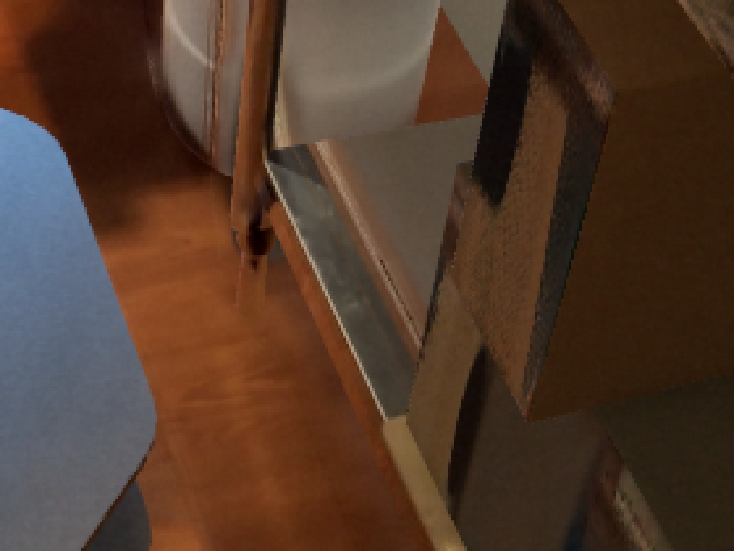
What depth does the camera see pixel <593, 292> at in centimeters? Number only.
105.5
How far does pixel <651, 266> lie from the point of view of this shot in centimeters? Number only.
105.6
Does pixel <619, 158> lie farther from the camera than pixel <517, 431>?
no
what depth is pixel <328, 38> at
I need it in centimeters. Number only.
180.7
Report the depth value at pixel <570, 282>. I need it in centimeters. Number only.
103.9
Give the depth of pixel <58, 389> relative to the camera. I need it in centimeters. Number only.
127.7
